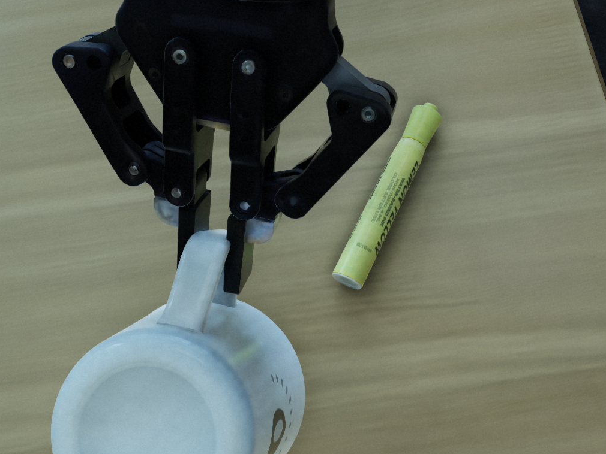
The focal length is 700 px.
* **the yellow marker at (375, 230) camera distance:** 38.7 centimeters
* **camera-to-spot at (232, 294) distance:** 32.3 centimeters
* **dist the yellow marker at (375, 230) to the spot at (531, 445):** 13.8 centimeters
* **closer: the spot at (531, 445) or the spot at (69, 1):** the spot at (531, 445)
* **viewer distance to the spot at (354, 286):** 39.1 centimeters
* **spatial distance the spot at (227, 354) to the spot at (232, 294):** 6.4 centimeters
